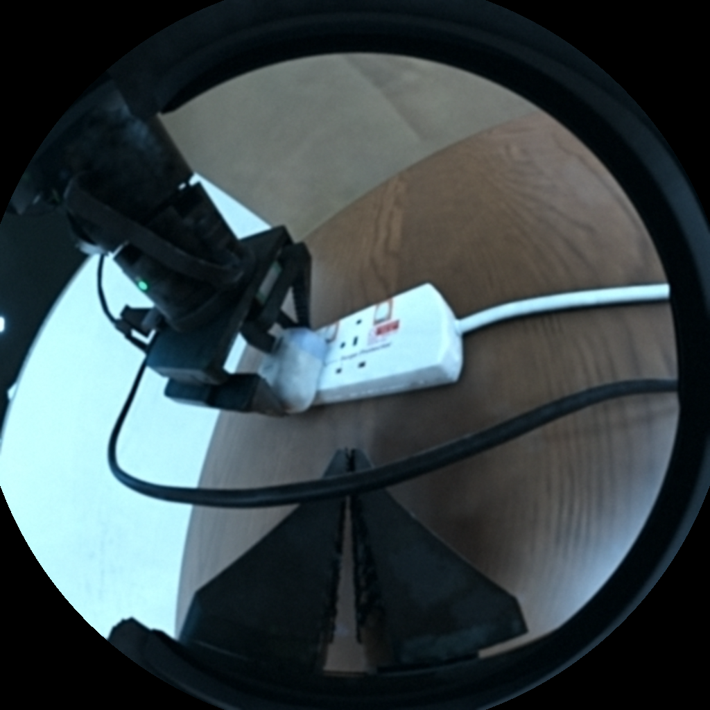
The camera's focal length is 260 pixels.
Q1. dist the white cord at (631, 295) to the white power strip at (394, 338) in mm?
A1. I'd say 147 mm.

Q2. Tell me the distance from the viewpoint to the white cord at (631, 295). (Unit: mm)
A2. Maybe 77 mm.

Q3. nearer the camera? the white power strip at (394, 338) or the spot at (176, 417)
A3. That's the white power strip at (394, 338).

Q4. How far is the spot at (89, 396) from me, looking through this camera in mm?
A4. About 243 mm.

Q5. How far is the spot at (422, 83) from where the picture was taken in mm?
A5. Close to 239 mm.

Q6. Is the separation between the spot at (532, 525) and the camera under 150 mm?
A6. yes

